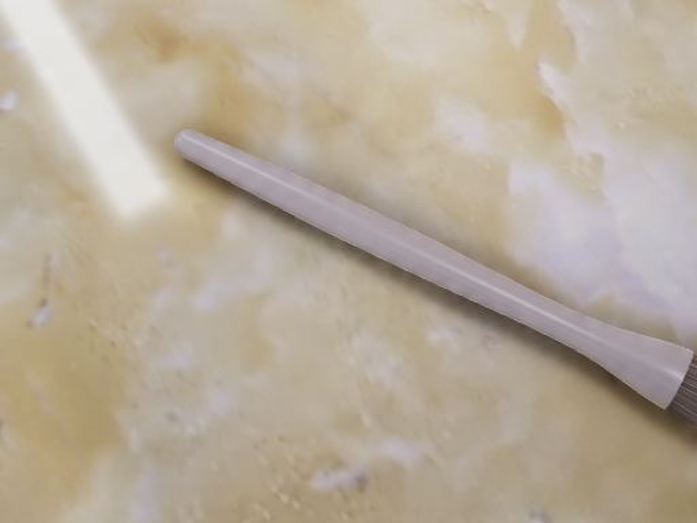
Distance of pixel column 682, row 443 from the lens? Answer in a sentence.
I'd say 21.1 cm.
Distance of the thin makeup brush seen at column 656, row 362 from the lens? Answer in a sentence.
I'd say 20.6 cm.
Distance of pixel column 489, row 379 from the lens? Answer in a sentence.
I'd say 22.0 cm.
